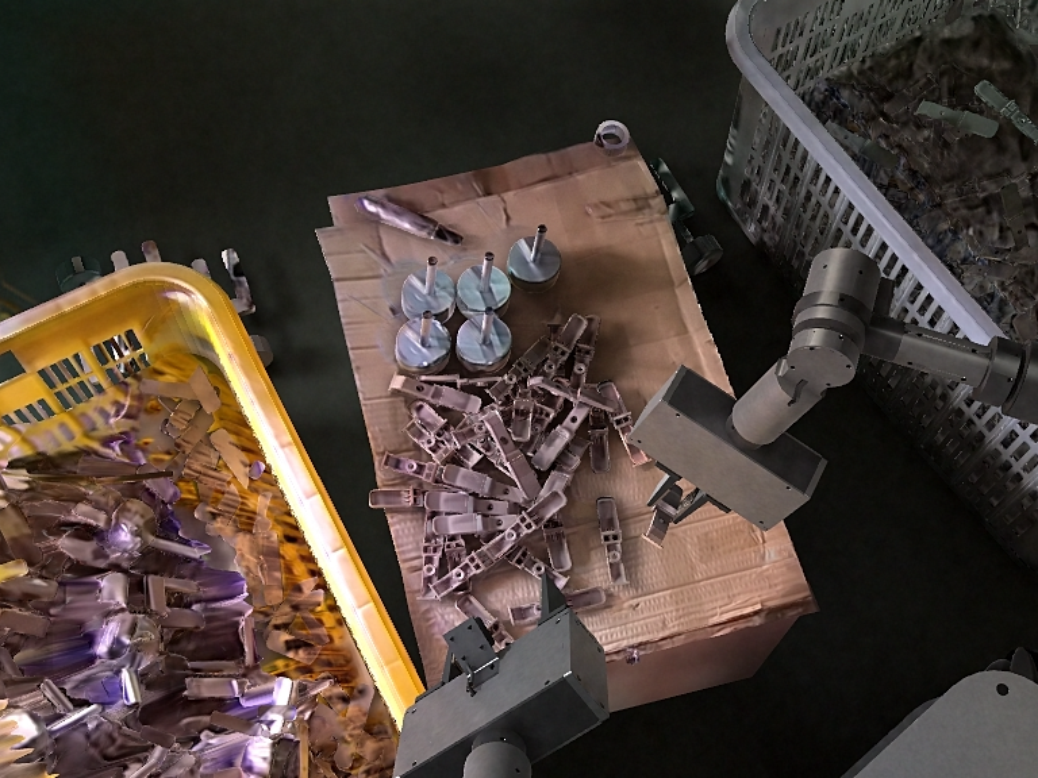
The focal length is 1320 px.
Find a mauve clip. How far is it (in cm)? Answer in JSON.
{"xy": [654, 536], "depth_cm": 119.6}
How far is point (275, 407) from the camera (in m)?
1.395
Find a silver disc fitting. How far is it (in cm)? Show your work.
Pixel: (489, 282)
Edge pixels: (457, 306), (506, 276)
Size in pixels = sqrt((506 - 457)^2 + (306 - 276)^2) = 57 px
True size ≈ 6.4 cm
Depth = focal length * true size / size in pixels = 1320 * 6.4 / 57 = 148.2 cm
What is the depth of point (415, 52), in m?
2.026
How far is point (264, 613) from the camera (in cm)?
148.1
